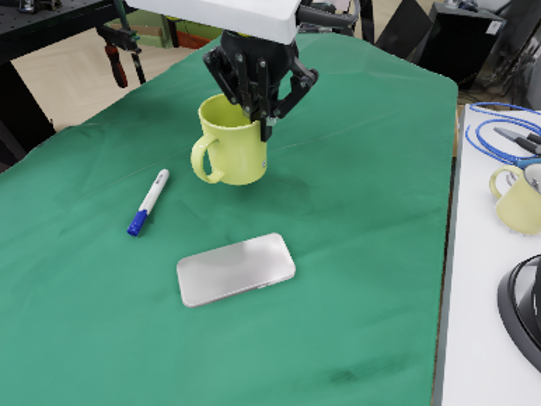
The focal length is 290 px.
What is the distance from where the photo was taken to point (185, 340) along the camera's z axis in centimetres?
32.2

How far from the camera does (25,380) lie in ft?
0.981

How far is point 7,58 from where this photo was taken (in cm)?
52.2

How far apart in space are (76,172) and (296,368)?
467 millimetres

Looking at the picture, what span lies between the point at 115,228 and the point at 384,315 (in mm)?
389

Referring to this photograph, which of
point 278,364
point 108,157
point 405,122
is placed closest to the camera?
point 278,364

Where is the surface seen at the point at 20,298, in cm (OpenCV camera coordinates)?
(-29.6, 11.9, 35.8)

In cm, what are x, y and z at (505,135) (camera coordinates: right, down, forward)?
(55.6, -15.3, 66.2)

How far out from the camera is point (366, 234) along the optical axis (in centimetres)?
42.9

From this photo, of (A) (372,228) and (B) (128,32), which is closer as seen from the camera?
(A) (372,228)

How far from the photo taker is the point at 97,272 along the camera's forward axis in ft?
1.263

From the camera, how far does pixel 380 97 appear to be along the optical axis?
28.09 inches

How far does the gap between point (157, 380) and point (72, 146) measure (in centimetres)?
45.3

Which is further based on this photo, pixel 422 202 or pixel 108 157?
pixel 108 157

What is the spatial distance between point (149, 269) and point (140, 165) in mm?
215

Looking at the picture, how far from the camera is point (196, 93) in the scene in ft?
2.285

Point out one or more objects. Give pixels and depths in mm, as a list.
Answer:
- silver smartphone (240, 270): 378 mm
- yellow green mug (220, 130): 362 mm
- black coiled strap (515, 335): 343 mm

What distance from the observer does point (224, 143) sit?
0.375 metres
